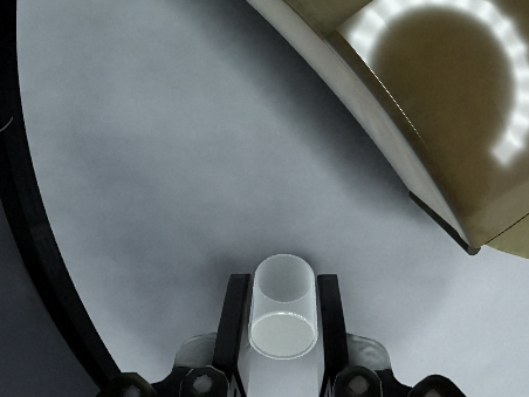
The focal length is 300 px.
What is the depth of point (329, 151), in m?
0.100
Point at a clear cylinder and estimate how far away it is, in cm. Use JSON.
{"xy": [292, 329], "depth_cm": 8.8}
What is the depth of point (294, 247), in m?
0.115
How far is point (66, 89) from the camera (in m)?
0.087
